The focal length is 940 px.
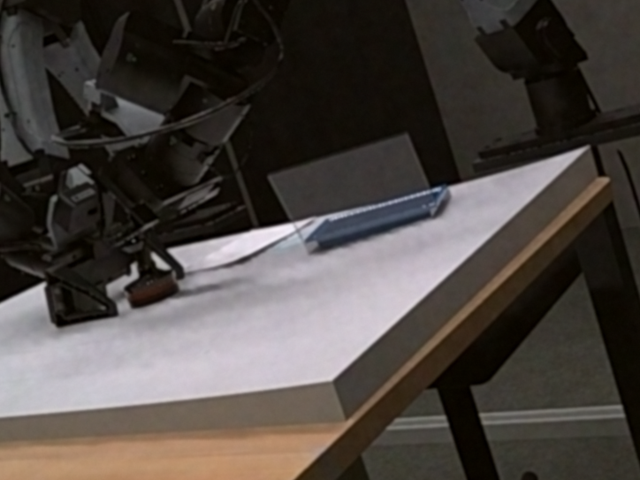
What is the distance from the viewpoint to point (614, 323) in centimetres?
105.8

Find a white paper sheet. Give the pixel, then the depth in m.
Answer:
(225, 253), 1.071 m

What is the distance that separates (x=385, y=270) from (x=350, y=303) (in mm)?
72

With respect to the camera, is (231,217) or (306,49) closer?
(231,217)

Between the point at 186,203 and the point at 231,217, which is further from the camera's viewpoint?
the point at 231,217

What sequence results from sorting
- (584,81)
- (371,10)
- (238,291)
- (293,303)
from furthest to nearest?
(371,10), (584,81), (238,291), (293,303)

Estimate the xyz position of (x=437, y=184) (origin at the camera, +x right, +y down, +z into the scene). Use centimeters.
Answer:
(34.2, -16.3, 273.0)

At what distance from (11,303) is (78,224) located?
342 mm

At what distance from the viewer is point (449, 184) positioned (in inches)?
106.80

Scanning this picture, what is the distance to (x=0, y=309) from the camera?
1.226 metres

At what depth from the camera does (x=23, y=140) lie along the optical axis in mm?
1071

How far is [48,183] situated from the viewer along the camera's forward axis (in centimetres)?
106.7

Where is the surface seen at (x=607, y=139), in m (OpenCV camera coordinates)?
(0.301, -0.106, 0.973)

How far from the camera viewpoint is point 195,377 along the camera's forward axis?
0.626m

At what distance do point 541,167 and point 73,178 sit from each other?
473mm

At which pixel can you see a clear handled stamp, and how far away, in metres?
(149, 281), 0.923 metres

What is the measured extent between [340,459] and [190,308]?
1.229 ft

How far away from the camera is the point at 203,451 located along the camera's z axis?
55.0 cm

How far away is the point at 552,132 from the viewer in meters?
1.009
